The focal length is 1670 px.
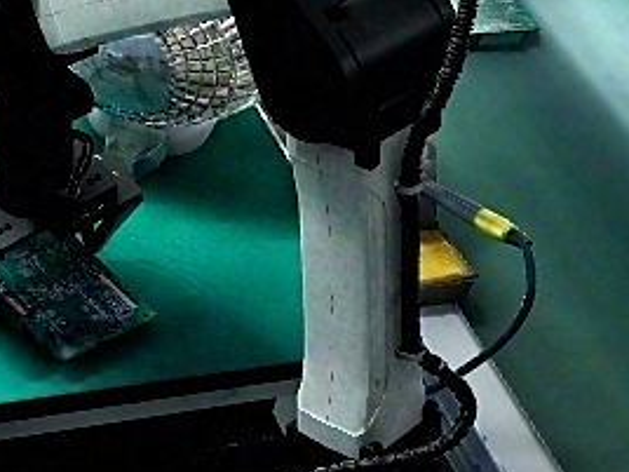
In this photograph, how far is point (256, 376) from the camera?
1.208 meters

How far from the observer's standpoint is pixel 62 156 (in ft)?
3.537

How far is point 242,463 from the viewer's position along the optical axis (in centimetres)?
144.0

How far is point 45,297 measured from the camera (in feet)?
3.867

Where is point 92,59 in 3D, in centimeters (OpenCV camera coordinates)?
(-16.3, -13.0, 122.2)

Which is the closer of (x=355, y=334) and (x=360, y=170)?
(x=360, y=170)

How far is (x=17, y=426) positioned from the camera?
116.8 cm

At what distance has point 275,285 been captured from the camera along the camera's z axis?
4.135 feet

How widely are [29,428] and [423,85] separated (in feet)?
1.511

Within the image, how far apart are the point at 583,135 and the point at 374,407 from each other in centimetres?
63.7

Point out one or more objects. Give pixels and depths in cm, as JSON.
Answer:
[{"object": "soldering iron cord", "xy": [479, 360], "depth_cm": 113.8}]

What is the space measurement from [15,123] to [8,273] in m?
0.186

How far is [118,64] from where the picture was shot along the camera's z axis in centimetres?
121.6

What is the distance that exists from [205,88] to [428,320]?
23.9 centimetres

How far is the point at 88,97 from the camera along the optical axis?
1.032 metres

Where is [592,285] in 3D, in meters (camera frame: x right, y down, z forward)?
(0.220, 0.039, 1.342)

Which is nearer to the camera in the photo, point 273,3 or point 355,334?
point 273,3
